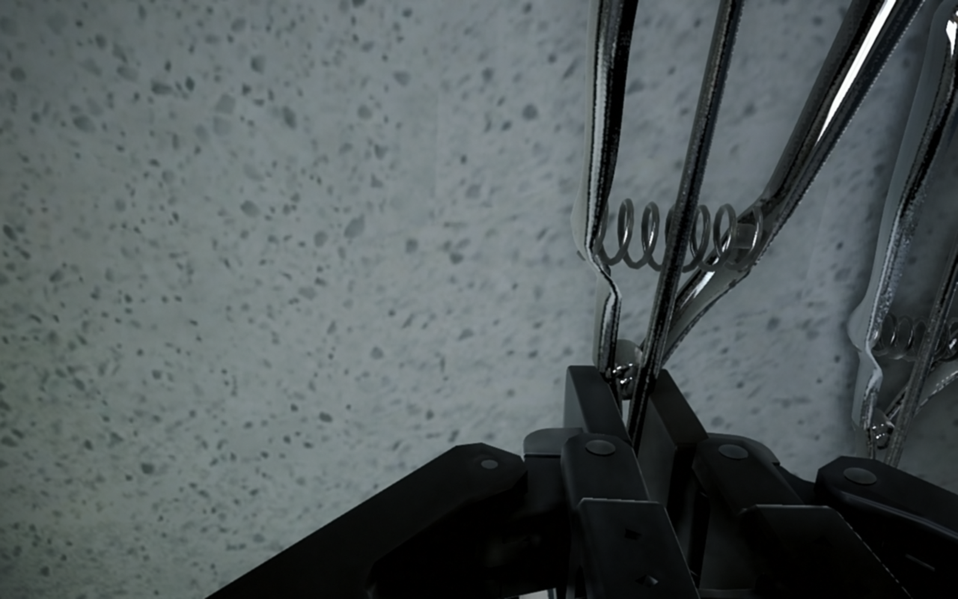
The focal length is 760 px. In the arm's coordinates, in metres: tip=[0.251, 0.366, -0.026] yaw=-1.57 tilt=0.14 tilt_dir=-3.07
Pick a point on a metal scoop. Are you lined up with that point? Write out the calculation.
Metal scoop: at (920, 177)
Going straight down, the gripper lands at: (578, 296)
Error right in the picture ≈ 0.080 m
Error up in the picture ≈ 0.045 m
Picture right, in the arm's axes = (cos(yaw), sin(yaw)) = (cos(-1.57), sin(-1.57)) = (0.001, -1.000)
Picture up, in the arm's axes = (-sin(yaw), cos(yaw)) = (1.000, 0.001)
Move = error right * picture right + error up * picture up = 0.080 * (0.001, -1.000) + 0.045 * (1.000, 0.001) = (0.045, -0.080) m
Goal = tip + move = (0.251, 0.366) + (0.045, -0.080) = (0.296, 0.286) m
Distance to move = sqrt(0.045^2 + (-0.080)^2) = 0.092 m
Lined up (within 0.02 m)? 0.092 >= 0.02, so no
